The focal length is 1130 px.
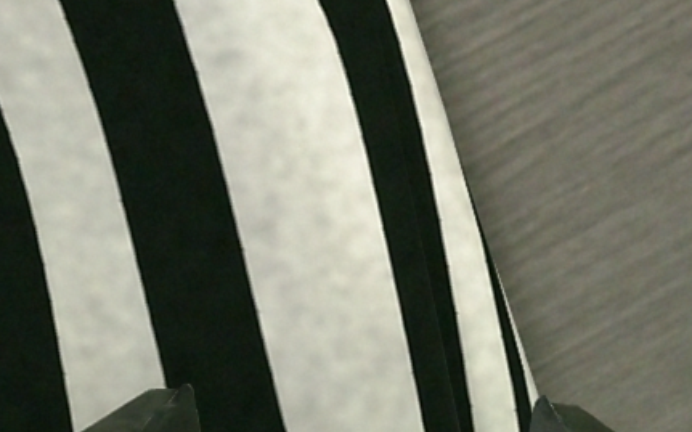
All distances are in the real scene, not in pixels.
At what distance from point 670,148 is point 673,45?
0.020 metres

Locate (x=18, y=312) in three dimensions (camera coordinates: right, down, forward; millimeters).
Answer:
(-55, 16, 193)

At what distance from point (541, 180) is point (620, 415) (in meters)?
0.049

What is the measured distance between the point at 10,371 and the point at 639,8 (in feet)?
0.446

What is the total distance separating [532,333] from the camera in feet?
0.739

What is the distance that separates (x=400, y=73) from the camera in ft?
0.679

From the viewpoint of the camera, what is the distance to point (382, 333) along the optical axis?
0.200m

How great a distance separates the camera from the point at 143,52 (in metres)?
0.197

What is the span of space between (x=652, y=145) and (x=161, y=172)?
0.097m

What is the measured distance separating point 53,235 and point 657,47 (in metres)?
0.121

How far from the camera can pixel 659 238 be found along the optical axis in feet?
0.734

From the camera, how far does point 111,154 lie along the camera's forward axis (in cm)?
19.8

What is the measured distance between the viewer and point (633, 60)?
223 mm

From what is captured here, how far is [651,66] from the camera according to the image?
22.3 cm

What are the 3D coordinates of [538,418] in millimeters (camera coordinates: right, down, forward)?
(22, 24, 132)

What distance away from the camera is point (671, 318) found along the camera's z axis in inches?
8.83

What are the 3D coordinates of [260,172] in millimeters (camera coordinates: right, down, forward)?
(-15, -8, 197)

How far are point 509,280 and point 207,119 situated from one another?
7.0 centimetres
